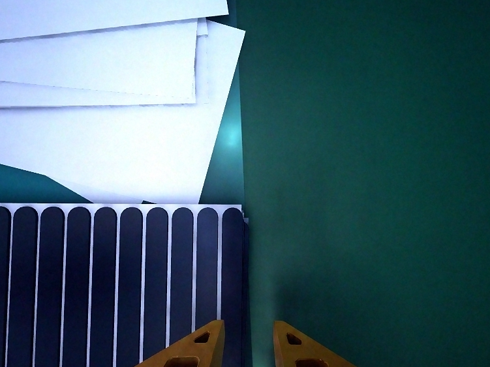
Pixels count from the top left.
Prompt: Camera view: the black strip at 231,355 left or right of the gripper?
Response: Left

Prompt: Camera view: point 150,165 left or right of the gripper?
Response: Left

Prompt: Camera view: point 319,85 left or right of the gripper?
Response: Right

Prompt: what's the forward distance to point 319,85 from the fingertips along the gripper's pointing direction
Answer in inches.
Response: Approx. 3.5 in

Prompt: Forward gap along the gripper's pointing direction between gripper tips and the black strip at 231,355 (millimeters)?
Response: Approx. 11 mm

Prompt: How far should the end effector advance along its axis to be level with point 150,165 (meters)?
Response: Approx. 0.060 m

